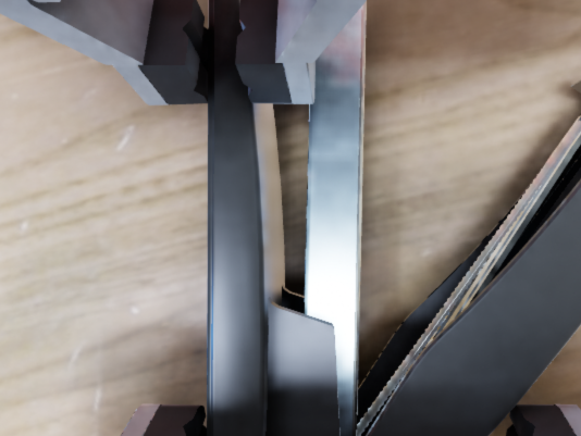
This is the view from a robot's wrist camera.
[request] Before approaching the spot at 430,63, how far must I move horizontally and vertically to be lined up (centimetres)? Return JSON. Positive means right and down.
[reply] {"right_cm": 2.4, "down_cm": -8.4}
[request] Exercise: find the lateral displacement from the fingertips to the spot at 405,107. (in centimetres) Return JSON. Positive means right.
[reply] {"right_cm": 1.6}
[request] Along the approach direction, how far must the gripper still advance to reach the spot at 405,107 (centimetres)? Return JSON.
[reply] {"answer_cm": 5.6}
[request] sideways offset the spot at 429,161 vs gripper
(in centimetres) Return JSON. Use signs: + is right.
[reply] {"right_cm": 2.4}
